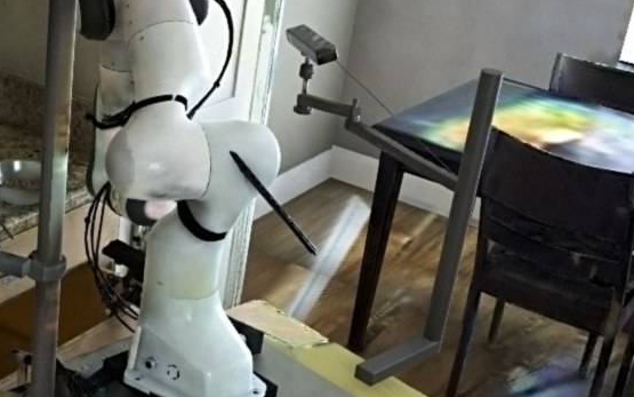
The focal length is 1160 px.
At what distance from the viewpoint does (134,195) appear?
1570 mm

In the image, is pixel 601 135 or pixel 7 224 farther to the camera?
pixel 601 135

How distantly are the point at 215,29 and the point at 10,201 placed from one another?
66.9 cm

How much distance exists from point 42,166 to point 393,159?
2.024m

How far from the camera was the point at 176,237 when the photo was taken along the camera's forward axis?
1636 millimetres

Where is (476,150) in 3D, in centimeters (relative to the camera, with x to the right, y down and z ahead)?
(25.2, -7.6, 187.4)

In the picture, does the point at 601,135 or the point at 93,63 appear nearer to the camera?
the point at 93,63

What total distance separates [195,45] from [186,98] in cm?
8.1

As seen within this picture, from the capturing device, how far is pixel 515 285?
127.29 inches

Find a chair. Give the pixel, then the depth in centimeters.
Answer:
(536, 285), 321.4 centimeters

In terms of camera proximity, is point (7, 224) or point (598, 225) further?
point (598, 225)

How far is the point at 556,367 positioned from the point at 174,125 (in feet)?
7.973

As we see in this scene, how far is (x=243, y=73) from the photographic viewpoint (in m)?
2.665

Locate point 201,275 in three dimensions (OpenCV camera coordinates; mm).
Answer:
(-164, 109, 1654)

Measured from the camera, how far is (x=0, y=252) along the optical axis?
1379mm

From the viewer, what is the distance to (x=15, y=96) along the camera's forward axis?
7.894 ft

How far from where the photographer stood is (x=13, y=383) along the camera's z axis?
1.890 meters

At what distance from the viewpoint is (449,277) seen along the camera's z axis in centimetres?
196.1
